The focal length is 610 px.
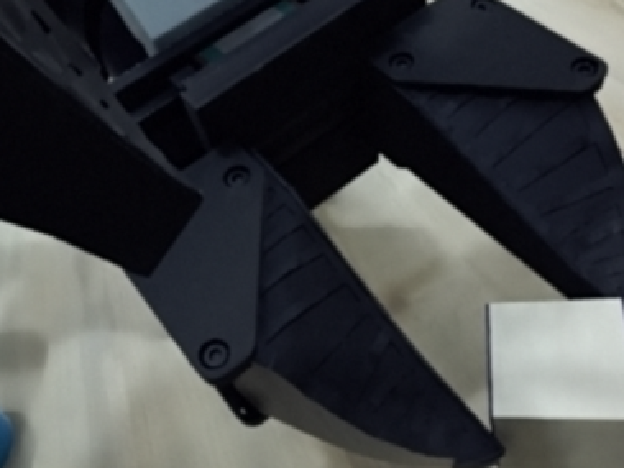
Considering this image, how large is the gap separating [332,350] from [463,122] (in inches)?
2.70

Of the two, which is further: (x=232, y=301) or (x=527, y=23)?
(x=527, y=23)

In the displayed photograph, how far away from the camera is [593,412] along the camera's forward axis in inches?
4.68

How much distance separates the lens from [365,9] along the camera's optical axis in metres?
0.16

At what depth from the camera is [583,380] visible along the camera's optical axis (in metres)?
0.12

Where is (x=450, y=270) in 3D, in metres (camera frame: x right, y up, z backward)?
(0.068, -0.018, -0.294)

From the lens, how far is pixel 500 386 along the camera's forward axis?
0.420ft

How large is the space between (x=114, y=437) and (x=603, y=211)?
246 millimetres

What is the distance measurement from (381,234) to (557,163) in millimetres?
178

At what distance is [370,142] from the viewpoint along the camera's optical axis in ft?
0.64

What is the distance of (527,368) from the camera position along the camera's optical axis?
12.9 cm

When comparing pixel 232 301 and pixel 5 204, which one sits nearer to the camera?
pixel 5 204

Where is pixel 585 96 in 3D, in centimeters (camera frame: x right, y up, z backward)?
(6.8, 3.4, -15.0)

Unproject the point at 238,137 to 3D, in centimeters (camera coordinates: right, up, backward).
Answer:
(-1.9, 2.5, -15.9)

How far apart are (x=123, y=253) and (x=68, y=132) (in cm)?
1.5

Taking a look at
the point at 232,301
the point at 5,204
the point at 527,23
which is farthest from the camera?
the point at 527,23

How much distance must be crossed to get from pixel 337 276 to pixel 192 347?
37 mm

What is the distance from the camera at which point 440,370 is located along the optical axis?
0.850 ft

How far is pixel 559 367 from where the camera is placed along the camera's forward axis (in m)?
0.13

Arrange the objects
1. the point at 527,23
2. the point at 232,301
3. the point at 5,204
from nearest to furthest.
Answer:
the point at 5,204 → the point at 232,301 → the point at 527,23

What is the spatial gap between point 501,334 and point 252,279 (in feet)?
0.19

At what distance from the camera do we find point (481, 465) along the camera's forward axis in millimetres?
131
